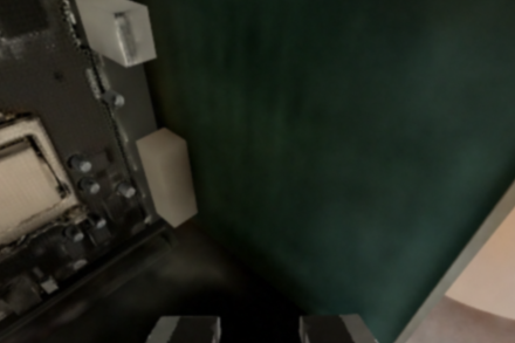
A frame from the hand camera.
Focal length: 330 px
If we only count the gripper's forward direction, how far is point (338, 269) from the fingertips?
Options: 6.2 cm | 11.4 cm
6.2 cm

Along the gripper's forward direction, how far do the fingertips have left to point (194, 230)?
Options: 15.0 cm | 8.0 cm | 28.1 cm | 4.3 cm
15.0 cm

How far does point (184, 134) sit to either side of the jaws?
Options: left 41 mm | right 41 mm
left 41 mm

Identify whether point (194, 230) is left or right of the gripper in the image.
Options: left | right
left

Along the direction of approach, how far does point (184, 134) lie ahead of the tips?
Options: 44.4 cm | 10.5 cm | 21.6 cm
10.5 cm

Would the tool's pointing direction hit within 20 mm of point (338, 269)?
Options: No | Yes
No

